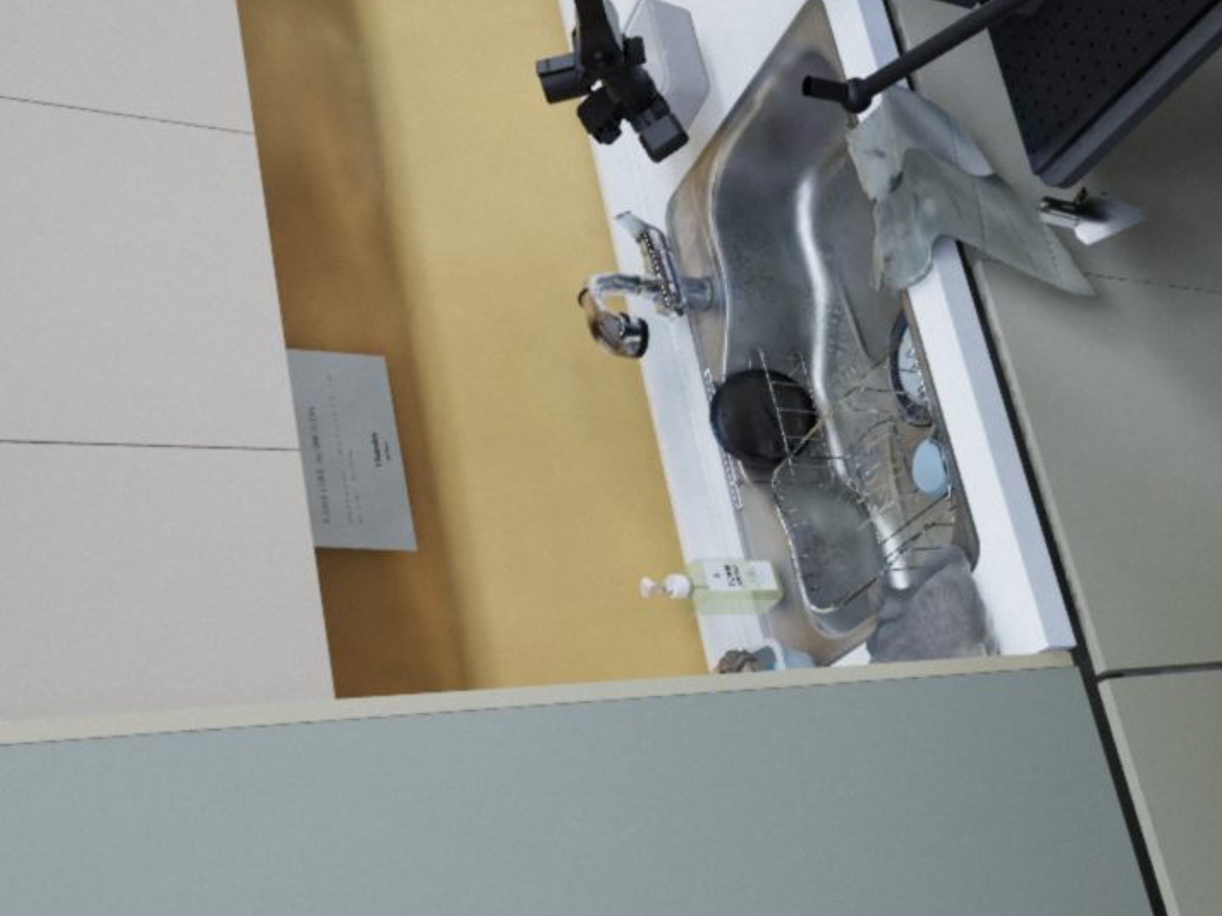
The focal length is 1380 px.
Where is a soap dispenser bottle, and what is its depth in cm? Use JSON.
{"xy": [739, 585], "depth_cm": 191.9}
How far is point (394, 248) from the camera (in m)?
2.015
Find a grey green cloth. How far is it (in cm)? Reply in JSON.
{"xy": [942, 198], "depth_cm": 165.5}
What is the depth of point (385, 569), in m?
1.828
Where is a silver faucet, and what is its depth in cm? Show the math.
Pixel: (657, 268)
Edge pixels: (641, 264), (701, 312)
Span in pixels = sqrt((701 - 641)^2 + (312 - 264)^2) = 77 px
Actual span: about 11.5 cm
Depth = focal length * actual span / span in pixels = 1380 * 11.5 / 77 = 206.1 cm
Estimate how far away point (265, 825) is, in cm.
104.5
